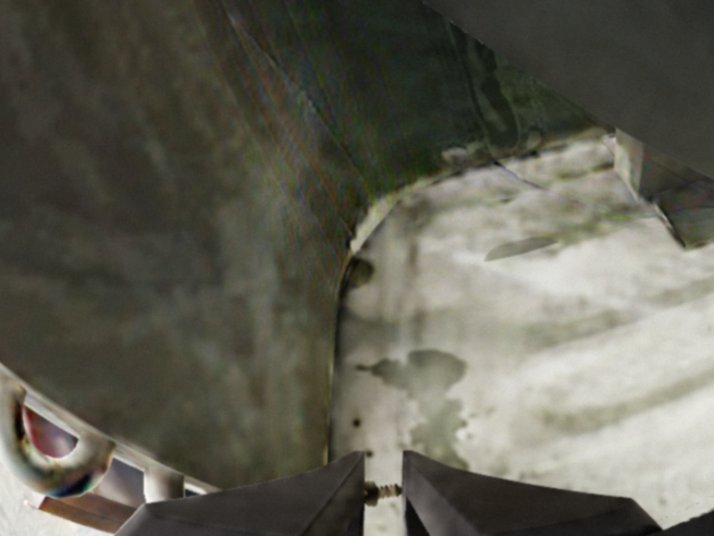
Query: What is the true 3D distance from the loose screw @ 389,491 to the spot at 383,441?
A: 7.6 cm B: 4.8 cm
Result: B: 4.8 cm
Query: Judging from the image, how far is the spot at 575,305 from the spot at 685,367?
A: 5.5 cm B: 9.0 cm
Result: A: 5.5 cm
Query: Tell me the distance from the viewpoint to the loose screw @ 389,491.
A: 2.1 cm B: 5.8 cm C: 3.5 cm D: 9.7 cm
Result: D: 9.7 cm
